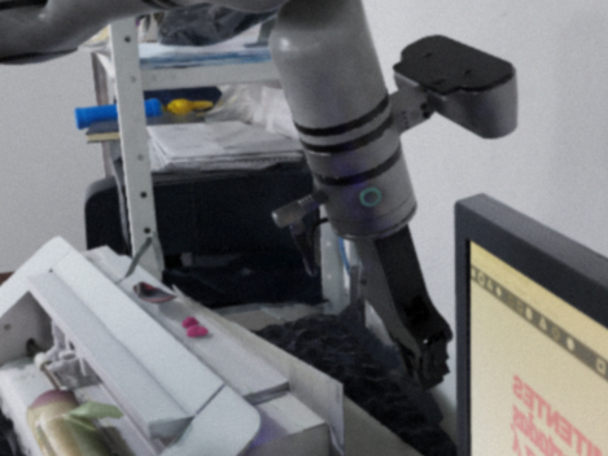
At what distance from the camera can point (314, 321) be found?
45.34 inches

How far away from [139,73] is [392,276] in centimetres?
64.0

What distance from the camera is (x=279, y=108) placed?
1.500 meters

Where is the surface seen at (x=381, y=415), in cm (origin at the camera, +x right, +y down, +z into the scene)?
(8.5, 20.6, 91.3)

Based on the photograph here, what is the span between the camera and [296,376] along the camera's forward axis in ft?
2.212

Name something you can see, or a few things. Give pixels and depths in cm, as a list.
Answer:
- gold roll [69, 432]: 72.1 cm

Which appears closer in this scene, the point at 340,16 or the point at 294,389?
the point at 340,16

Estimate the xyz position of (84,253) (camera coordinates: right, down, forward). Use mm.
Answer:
(-282, 33, 1065)

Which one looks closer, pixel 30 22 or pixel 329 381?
pixel 30 22

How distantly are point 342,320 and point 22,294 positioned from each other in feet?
1.419

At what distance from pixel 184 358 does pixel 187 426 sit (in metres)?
0.080

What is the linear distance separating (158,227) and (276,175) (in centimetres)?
19.3

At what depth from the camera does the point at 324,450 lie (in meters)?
0.639

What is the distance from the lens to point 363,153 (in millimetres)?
473

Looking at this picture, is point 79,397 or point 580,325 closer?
point 580,325

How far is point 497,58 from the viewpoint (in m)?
0.499

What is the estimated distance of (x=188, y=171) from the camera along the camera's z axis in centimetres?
125.2

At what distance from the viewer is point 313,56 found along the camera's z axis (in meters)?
0.440
